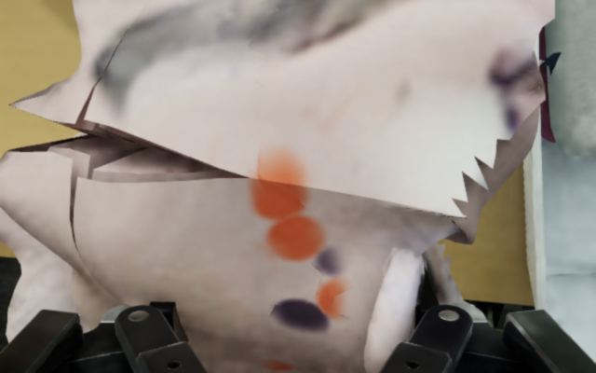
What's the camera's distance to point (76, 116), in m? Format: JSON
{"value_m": 0.173}
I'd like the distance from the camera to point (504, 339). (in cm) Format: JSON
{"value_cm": 16.2}
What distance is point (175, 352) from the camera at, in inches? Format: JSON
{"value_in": 5.7}
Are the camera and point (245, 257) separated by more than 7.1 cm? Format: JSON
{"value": true}
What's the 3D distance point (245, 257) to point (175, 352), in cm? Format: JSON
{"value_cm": 3.7}
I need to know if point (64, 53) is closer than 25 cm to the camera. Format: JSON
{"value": false}
